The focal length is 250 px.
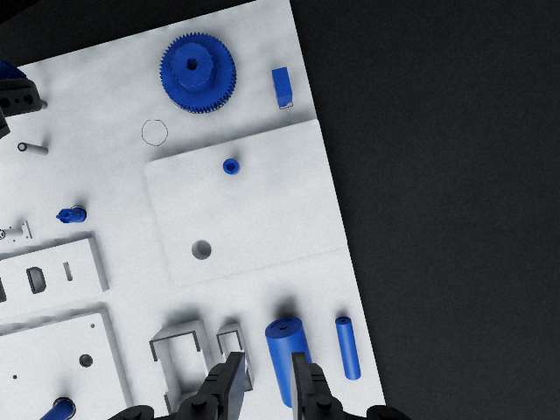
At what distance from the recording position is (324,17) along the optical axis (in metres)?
0.217

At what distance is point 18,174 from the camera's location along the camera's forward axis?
22.3 centimetres

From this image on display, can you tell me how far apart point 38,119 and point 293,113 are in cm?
22.5

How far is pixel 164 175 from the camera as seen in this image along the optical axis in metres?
0.207

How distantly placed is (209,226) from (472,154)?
0.238 metres

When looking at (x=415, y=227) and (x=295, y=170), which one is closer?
(x=295, y=170)

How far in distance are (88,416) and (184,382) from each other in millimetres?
88

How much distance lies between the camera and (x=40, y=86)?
0.219m

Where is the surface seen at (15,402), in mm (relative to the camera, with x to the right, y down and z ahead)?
(-238, 173, 224)

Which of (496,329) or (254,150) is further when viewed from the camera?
(496,329)

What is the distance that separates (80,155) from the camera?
8.71 inches

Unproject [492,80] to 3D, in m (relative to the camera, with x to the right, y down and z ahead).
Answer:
(0.184, -0.112, 0.217)

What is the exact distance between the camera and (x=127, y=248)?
0.736 ft

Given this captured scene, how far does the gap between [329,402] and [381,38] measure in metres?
0.263

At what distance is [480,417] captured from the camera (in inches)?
9.10

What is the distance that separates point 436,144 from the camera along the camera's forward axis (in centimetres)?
22.0

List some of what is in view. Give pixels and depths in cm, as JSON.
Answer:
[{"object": "thin blue rod", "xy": [348, 334], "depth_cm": 20.9}, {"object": "small blue stepped cylinder", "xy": [80, 213], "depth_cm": 21.8}, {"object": "large blue gear", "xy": [199, 88], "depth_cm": 20.2}]
